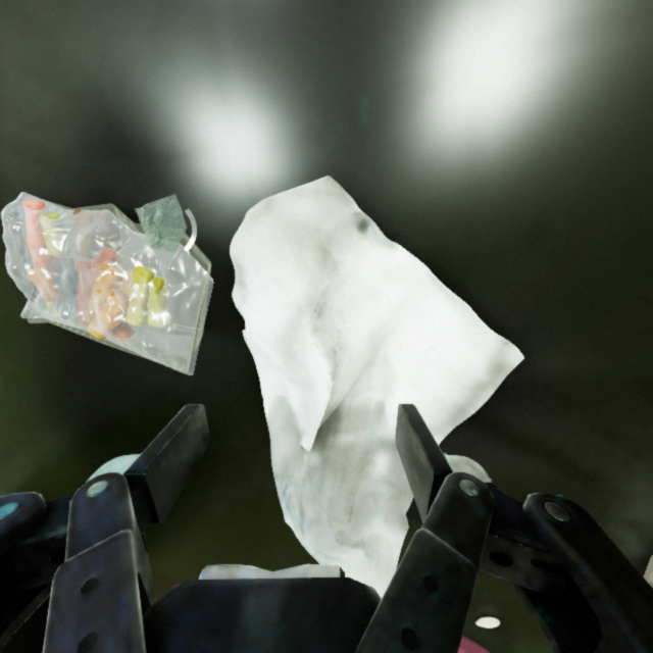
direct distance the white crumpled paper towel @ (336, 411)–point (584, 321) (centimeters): 13
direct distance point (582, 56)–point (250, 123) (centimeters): 14
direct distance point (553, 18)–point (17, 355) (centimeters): 39
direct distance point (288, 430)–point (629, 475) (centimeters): 20
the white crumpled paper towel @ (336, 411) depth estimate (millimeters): 138
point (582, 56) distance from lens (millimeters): 101
